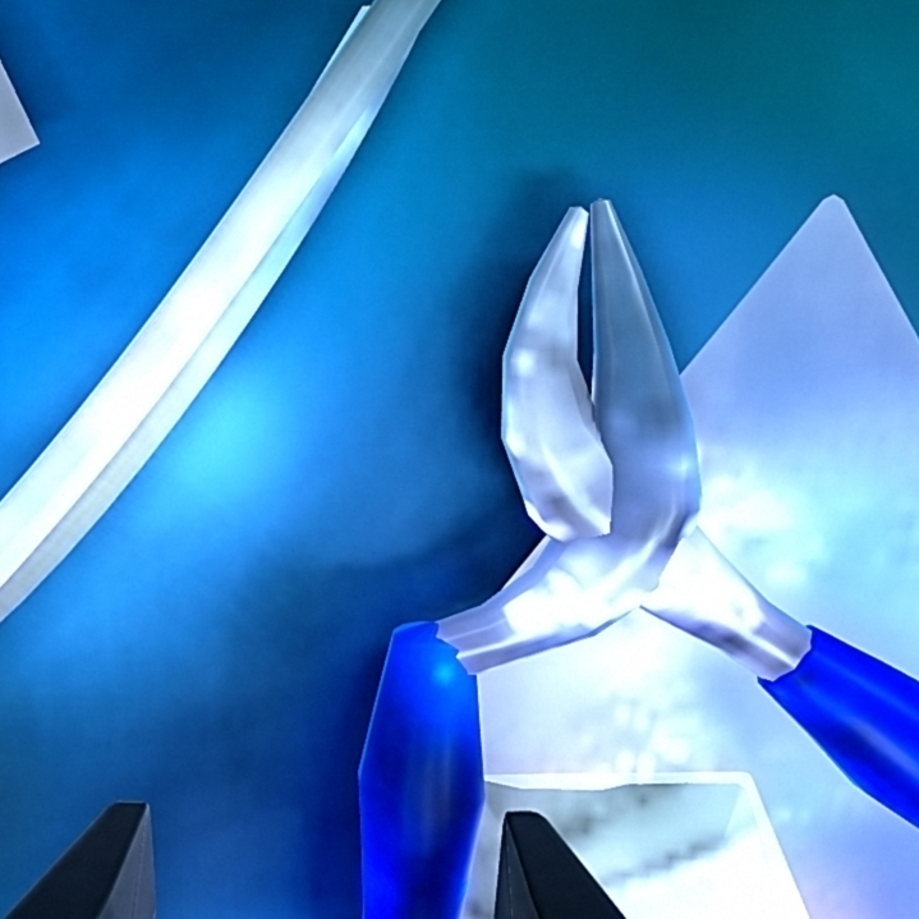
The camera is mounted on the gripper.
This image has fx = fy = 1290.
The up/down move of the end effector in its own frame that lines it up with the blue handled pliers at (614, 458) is 3 cm up.
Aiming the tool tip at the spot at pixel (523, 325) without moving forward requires 2 cm to the right and 4 cm up.
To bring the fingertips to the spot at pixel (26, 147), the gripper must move 2 cm to the left, 5 cm up and 2 cm forward.
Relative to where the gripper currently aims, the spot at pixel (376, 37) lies 0 cm to the right and 6 cm up.
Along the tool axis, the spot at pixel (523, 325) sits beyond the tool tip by 2 cm.
